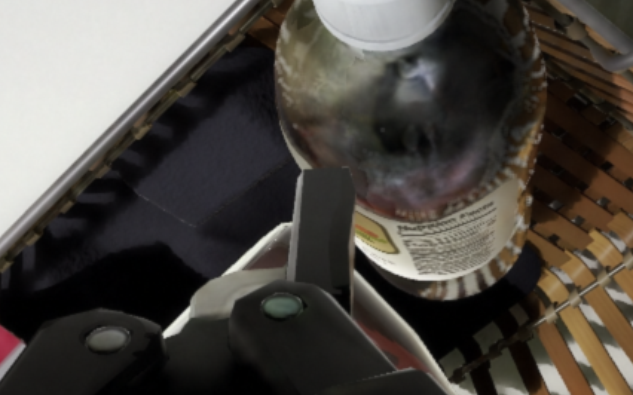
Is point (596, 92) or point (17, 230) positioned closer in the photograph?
point (17, 230)

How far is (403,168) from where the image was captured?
25.7cm

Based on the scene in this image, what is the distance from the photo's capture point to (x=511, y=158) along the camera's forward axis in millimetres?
270

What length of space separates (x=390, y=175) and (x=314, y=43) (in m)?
0.04

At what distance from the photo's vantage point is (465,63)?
0.807ft

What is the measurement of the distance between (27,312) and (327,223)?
0.30m

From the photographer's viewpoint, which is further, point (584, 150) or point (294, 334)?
point (584, 150)

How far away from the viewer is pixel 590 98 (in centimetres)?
37.4

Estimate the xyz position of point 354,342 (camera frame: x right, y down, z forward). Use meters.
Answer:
(0.004, 0.015, 0.116)

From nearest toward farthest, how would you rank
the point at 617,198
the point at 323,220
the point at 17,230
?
the point at 323,220 < the point at 17,230 < the point at 617,198

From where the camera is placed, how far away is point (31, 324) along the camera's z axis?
1.408ft

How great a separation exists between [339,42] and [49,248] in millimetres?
206

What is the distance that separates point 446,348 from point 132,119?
9.32 inches

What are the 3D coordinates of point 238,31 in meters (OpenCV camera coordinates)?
(-0.019, -0.039, 0.270)

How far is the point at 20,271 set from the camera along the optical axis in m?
0.43

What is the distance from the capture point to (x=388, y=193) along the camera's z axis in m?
0.27

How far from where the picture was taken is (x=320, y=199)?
0.15 m
